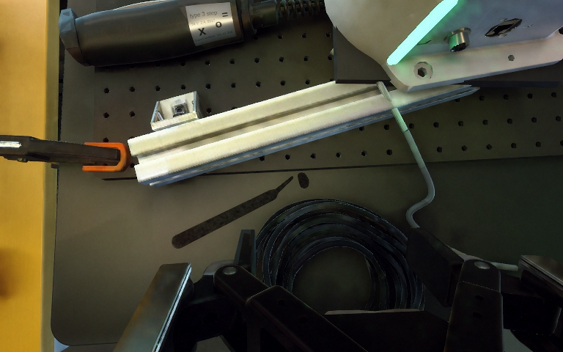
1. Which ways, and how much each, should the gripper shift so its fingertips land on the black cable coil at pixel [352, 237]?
0.043m to the right, 0.050m down, 0.098m forward
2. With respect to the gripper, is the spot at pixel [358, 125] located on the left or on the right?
right
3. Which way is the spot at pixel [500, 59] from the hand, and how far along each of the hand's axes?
0.165m to the right, 0.107m up, 0.110m forward
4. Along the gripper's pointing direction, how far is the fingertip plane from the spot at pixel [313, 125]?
roughly 0.106m
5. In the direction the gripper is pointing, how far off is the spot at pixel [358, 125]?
roughly 0.137m
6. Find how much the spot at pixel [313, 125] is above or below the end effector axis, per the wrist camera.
0.053m up
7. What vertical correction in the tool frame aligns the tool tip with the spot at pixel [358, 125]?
0.049m up
